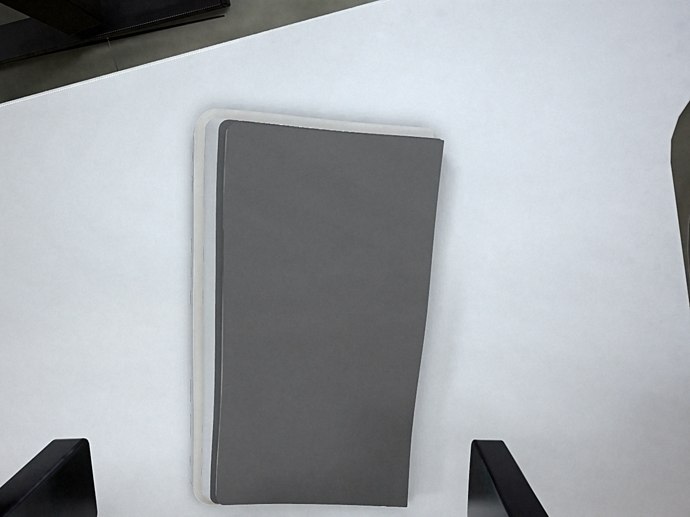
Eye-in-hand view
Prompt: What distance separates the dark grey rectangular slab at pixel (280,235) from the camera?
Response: 18.1 cm

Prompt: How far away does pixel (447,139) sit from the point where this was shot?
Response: 19.7 cm

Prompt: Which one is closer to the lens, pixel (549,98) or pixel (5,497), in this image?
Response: pixel (5,497)

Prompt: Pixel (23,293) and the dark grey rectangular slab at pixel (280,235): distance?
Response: 12.6 cm

